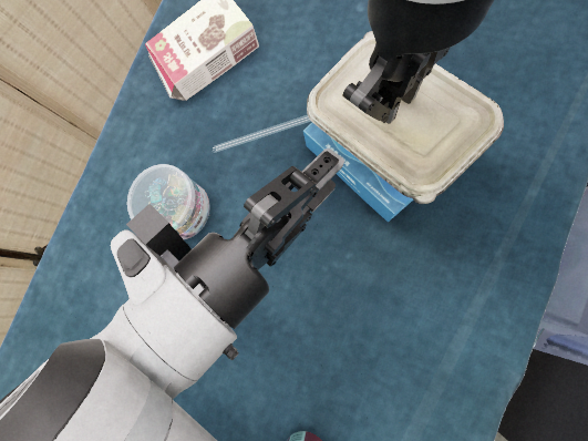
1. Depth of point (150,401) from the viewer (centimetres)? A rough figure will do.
17 cm
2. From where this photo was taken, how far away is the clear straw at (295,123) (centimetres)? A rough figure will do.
50 cm
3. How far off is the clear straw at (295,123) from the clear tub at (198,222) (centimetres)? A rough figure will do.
20 cm
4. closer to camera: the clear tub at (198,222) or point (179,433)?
point (179,433)
